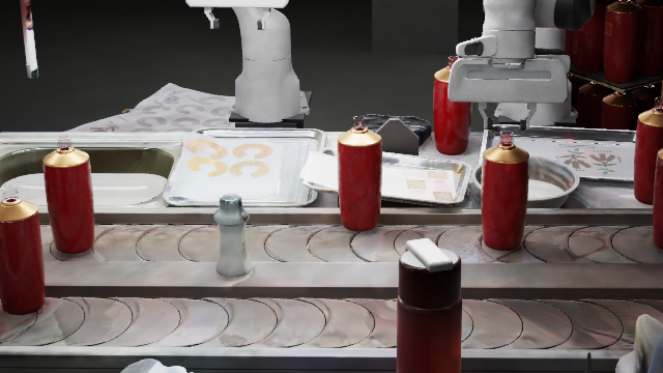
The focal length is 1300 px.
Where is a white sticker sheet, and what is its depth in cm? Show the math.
Pixel: (249, 182)
Edges: (177, 164), (279, 173)
Size in pixels = √((279 − 177)² + (173 − 164)²) = 102 px
Real size ≈ 21.1 cm
Distance from the camera = focal length × real size ÷ size in pixels = 1300 × 21.1 ÷ 102 = 268.9 cm
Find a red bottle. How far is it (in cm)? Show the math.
Pixel: (497, 214)
Edges: (502, 250), (507, 130)
Size in pixels = √((507 − 502)² + (250 − 130)²) = 120 px
Real size ≈ 20.8 cm
Distance from the camera = focal length × real size ÷ size in pixels = 1300 × 20.8 ÷ 120 = 225.3 cm
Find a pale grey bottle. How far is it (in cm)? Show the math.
Pixel: (231, 234)
Edges: (230, 211), (234, 277)
Size in pixels = √((234 − 230)² + (277 − 211)²) = 66 px
Real size ≈ 11.4 cm
Distance from the camera = focal length × real size ÷ size in pixels = 1300 × 11.4 ÷ 66 = 224.5 cm
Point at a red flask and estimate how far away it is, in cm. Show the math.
Pixel: (427, 302)
Edges: (397, 305), (462, 305)
Size in pixels = 462 − 397 = 65 px
Real size ≈ 8.2 cm
Distance from the camera = focal length × real size ÷ size in pixels = 1300 × 8.2 ÷ 65 = 164.0 cm
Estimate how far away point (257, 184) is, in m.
2.599
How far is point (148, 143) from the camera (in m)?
2.804
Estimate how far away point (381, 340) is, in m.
1.962
